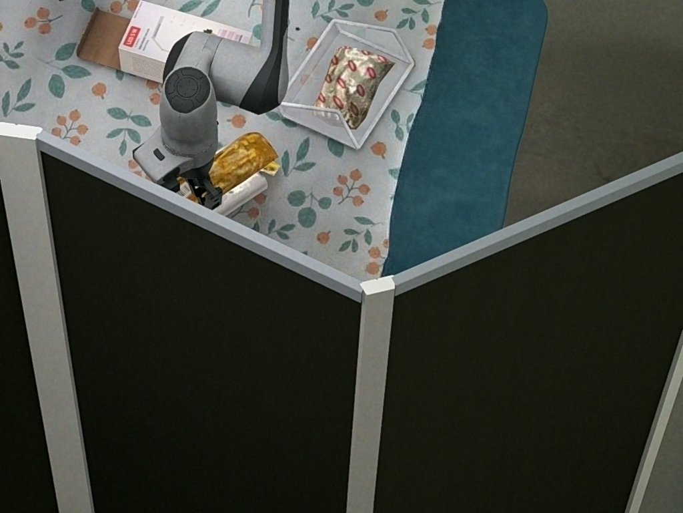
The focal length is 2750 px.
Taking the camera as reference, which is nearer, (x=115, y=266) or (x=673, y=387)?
(x=115, y=266)

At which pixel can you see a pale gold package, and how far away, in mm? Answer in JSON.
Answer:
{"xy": [354, 99], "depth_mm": 4573}

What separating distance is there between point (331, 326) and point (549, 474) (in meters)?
0.88

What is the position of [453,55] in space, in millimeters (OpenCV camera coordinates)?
(189, -340, 4656)

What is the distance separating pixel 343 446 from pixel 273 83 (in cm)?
67.1

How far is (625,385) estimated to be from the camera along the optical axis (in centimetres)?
403.1

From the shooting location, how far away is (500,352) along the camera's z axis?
367.9 cm

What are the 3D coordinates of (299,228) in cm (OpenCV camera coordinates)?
(-6.8, -4.5, 449.9)

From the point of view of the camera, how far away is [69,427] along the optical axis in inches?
165.44

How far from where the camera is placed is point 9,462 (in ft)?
14.07

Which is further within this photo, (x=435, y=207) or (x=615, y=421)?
(x=435, y=207)

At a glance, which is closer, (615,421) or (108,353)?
(108,353)

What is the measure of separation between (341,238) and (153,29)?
473 mm

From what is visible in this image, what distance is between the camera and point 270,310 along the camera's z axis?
3.50 meters

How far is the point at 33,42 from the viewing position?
464.5 cm

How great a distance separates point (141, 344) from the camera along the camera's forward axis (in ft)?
12.49

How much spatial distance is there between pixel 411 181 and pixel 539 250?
3.664 feet

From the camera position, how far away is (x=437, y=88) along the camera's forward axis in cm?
462.6
